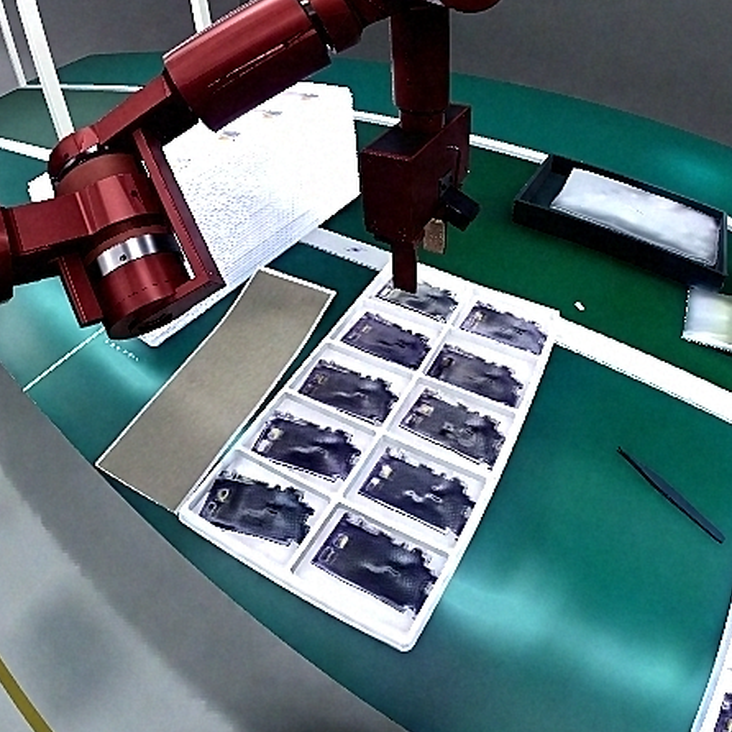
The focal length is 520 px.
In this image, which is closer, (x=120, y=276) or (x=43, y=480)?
(x=120, y=276)

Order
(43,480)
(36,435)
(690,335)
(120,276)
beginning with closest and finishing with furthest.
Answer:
1. (120,276)
2. (690,335)
3. (43,480)
4. (36,435)

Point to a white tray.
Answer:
[320,588]

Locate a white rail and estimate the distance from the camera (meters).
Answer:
(593, 348), 0.546 meters

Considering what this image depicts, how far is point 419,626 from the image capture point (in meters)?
0.35

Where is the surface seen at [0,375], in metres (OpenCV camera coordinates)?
(-1.318, 0.049, 1.575)

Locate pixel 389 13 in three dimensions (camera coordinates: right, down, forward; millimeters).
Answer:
(21, -233, 293)

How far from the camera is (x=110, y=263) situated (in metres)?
0.28

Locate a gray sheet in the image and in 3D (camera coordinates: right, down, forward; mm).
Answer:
[296,306], at (-81, -70, 602)

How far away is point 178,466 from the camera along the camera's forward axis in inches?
18.11

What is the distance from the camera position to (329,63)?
30.0 centimetres

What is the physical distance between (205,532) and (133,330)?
0.19m

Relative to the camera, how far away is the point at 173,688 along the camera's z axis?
92.9 centimetres

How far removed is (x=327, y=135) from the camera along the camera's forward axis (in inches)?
26.42

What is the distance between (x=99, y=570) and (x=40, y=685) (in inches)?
13.35

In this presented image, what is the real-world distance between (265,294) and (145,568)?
2.867 ft

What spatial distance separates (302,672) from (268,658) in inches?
3.15

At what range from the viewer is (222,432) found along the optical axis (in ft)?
1.60

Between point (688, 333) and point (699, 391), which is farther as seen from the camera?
point (688, 333)

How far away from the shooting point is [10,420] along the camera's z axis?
56.36 inches
